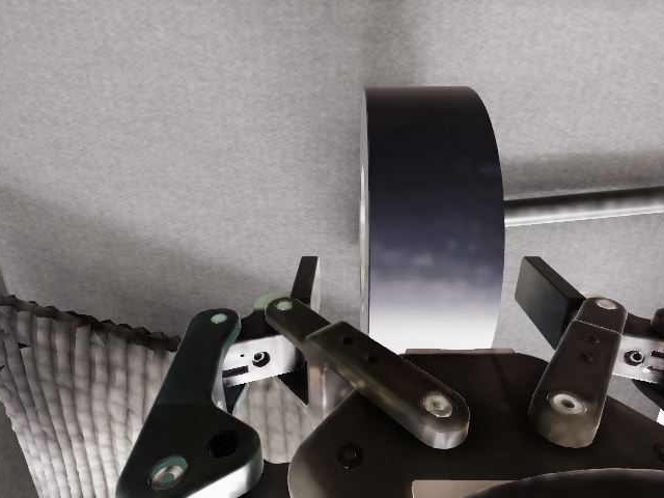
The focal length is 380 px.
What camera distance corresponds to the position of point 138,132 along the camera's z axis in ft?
0.880

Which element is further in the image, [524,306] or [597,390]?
[524,306]

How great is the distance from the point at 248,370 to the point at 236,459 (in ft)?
0.153

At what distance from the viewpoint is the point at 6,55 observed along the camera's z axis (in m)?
0.254

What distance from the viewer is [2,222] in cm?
30.0

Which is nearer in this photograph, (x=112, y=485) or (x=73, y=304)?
(x=112, y=485)

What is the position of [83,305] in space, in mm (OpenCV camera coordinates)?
(-206, 47, 326)

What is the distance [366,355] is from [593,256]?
0.282 metres

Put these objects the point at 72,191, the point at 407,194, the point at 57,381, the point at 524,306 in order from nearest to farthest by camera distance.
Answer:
the point at 407,194, the point at 524,306, the point at 57,381, the point at 72,191

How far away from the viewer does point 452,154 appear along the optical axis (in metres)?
0.135

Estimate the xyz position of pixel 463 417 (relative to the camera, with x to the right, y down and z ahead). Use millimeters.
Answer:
(25, 32, 70)

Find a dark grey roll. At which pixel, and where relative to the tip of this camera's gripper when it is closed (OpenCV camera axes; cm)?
(423, 213), offset (-0.5, -1.9, -4.2)

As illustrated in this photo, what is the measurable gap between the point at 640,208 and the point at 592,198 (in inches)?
1.29

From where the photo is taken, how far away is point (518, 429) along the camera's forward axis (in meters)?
0.075

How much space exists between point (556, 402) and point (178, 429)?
7.4 cm

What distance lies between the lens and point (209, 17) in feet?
0.784

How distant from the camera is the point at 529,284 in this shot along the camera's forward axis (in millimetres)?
147

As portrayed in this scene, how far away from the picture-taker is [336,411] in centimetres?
8.1
